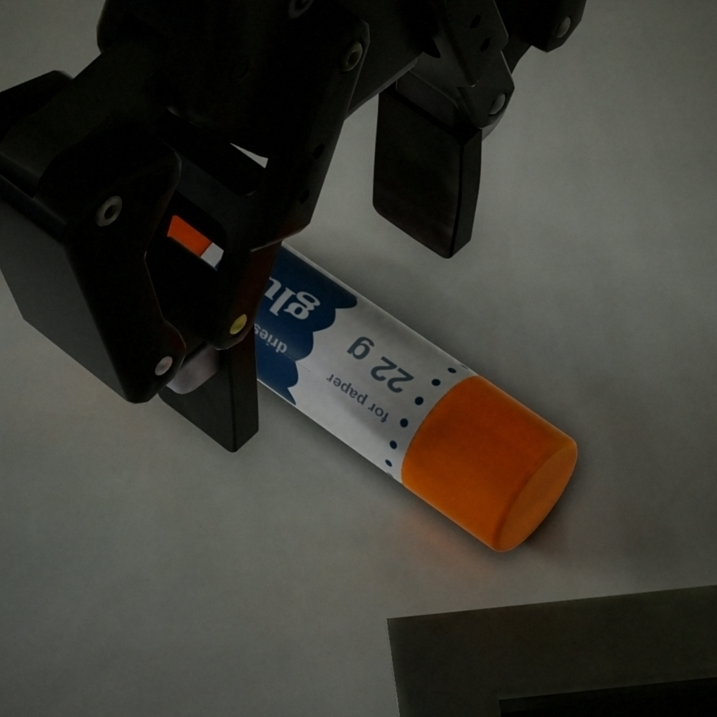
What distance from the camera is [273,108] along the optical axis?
325 millimetres

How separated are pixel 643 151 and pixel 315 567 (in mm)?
136

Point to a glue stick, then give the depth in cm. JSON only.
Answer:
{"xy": [341, 371], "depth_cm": 41.1}

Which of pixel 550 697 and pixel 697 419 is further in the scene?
pixel 697 419

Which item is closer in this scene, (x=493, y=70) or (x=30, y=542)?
(x=493, y=70)

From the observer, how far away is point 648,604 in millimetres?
407

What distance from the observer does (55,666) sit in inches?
15.76

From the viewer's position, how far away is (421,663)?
1.310ft

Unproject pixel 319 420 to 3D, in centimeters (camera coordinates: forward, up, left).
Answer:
(42.0, -1.3, 0.8)

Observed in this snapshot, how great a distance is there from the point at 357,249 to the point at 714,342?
0.08m

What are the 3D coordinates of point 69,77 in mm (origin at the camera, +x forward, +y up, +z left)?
(314, 44, 45)

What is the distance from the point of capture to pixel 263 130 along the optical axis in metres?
0.33

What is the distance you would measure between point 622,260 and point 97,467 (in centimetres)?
12.7

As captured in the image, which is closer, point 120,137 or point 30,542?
point 120,137

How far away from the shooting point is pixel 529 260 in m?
0.46

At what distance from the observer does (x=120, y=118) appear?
30.4 cm

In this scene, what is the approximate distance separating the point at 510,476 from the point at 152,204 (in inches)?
4.55

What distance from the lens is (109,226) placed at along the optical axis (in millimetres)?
302
